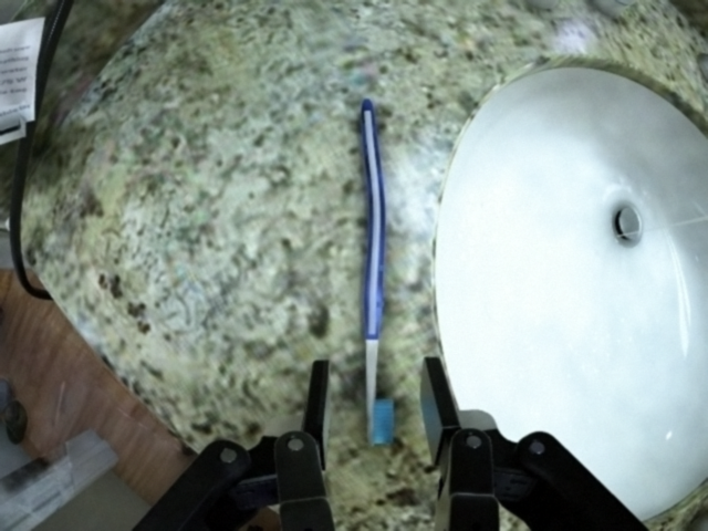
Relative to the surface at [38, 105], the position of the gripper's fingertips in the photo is lower.
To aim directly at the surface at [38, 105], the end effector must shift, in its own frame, up.
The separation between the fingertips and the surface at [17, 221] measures 21.8 cm.
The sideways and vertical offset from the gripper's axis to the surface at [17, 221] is 20.7 cm left and 5.9 cm up.
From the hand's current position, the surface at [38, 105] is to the left.
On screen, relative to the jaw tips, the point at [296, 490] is lower.
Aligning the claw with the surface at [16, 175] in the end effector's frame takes 19.1 cm left and 8.7 cm up.
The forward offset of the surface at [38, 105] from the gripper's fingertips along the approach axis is 2.7 cm.
